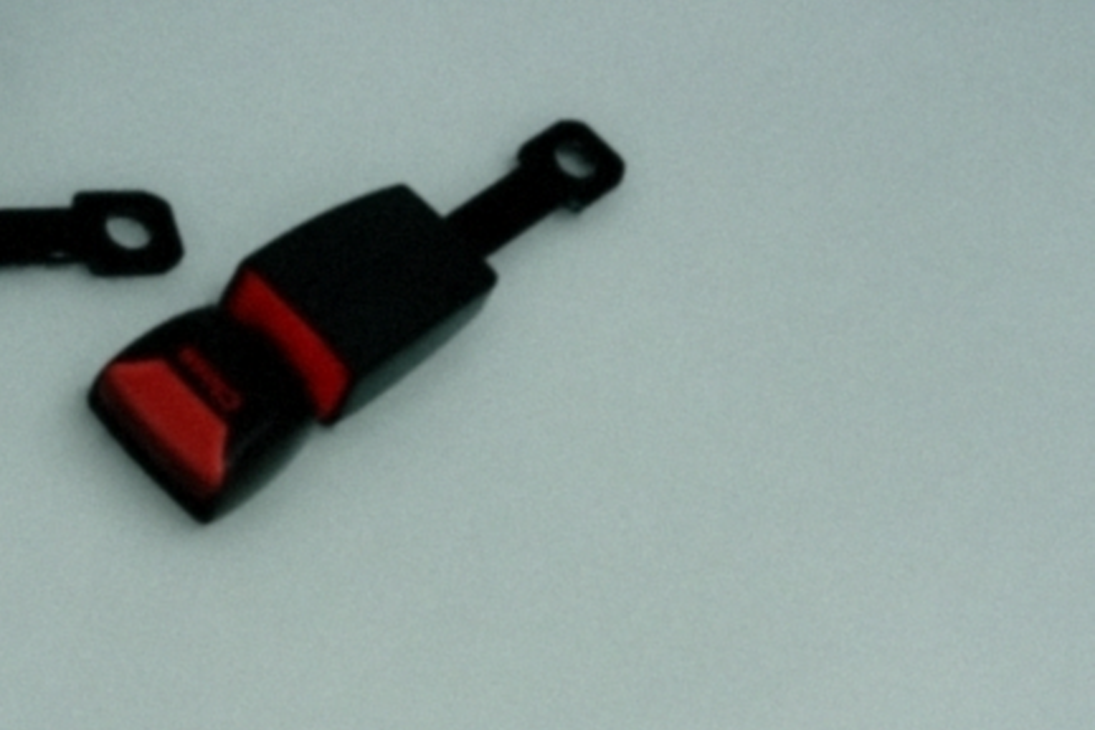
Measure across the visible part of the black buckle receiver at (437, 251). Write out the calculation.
Actual span ~ 4.6 cm
Endpoints: (386, 187), (483, 308)
Apparent span = sqrt((483 - 386)**2 + (308 - 187)**2) = 155 px
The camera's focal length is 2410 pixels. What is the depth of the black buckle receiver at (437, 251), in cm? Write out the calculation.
Depth = focal length * actual span / apparent span = 2410 * 4.6 / 155 = 71.5 cm
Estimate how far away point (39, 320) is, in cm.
68.5
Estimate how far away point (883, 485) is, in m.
0.738
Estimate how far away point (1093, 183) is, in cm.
83.8
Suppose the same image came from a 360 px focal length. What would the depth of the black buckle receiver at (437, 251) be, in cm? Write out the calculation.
Depth = focal length * actual span / apparent span = 360 * 4.6 / 155 = 10.7 cm
